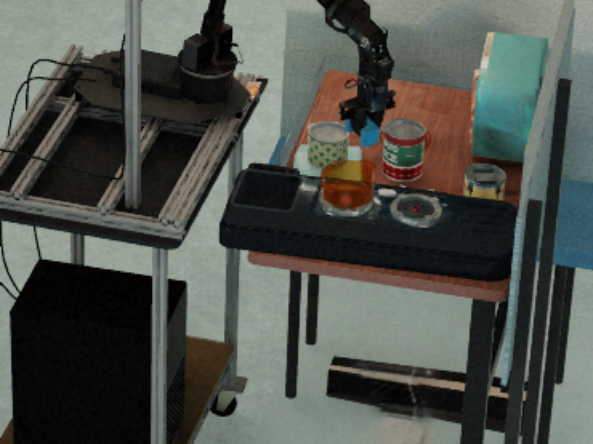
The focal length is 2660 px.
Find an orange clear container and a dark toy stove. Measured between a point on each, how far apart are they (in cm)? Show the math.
Orange clear container: pixel (340, 191), depth ≈ 420.5 cm
Dark toy stove: pixel (271, 210), depth ≈ 421.7 cm
Difference across the image ≈ 11.4 cm
Depth difference = 421.7 − 420.5 = 1.2 cm
Total distance = √(difference across the image² + depth difference²) = √(11.4² + 1.2²) = 11.5 cm
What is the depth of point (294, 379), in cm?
497.6
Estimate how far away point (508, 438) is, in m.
4.27
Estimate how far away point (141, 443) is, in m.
4.48
